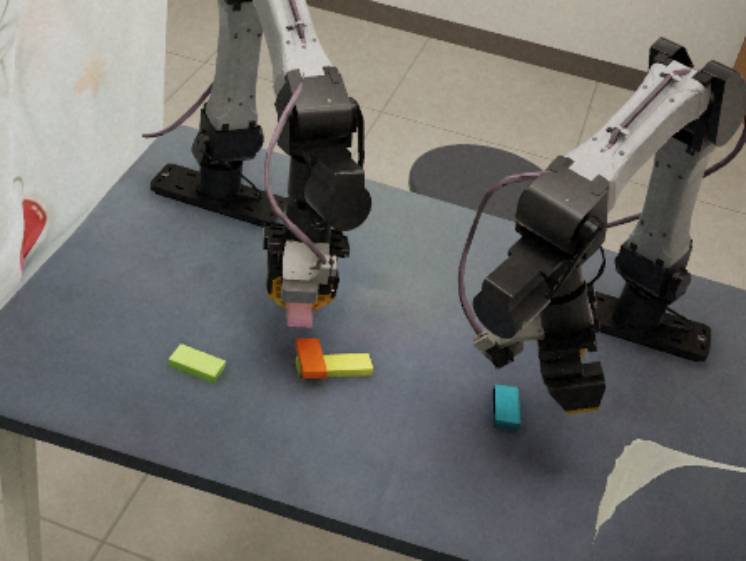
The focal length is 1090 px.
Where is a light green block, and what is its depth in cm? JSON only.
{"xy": [193, 362], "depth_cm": 132.8}
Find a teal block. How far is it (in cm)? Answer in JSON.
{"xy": [510, 412], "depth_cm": 132.1}
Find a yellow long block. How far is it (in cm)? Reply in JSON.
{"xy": [357, 362], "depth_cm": 136.1}
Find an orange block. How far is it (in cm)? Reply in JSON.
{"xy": [315, 357], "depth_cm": 134.2}
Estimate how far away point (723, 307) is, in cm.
155.6
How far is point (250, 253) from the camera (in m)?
1.532
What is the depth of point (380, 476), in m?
1.234
